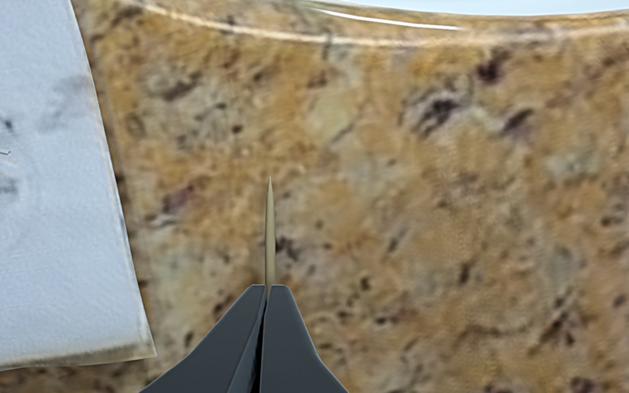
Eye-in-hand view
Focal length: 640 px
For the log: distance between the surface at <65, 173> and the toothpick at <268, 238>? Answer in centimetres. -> Roughly 4.3 centimetres.
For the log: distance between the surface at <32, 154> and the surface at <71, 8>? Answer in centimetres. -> Roughly 3.0 centimetres.
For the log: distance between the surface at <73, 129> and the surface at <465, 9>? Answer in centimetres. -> Roughly 14.8 centimetres.
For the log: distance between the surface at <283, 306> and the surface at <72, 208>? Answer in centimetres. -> Roughly 5.1 centimetres.
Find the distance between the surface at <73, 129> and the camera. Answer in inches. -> The depth is 5.0 inches.
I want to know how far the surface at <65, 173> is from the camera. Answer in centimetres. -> Around 12.8 centimetres.
